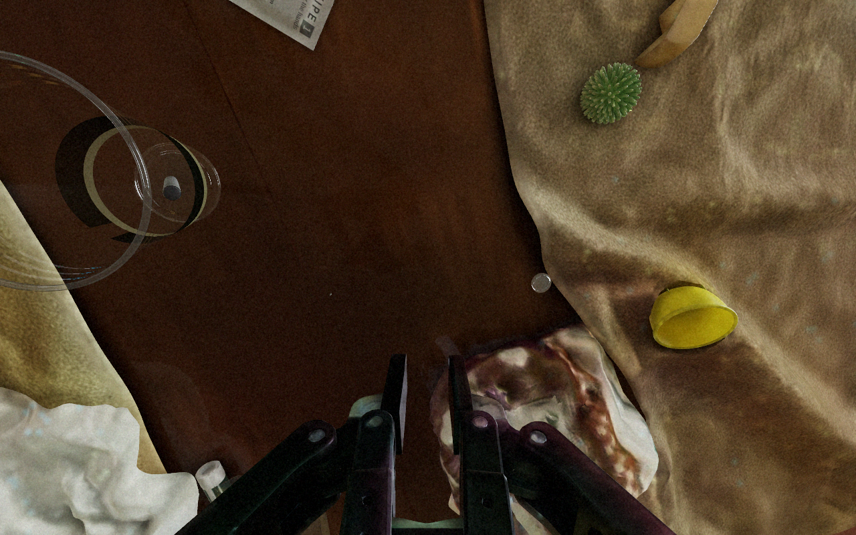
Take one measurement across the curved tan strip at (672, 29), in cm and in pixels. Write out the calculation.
Real span ≈ 3.1 cm
Edges: (659, 21), (693, 41)
Span in the image = √((693 - 659)² + (41 - 21)²) = 39 px
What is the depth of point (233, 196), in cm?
24.5
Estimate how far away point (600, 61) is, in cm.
24.8
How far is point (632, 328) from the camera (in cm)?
28.9
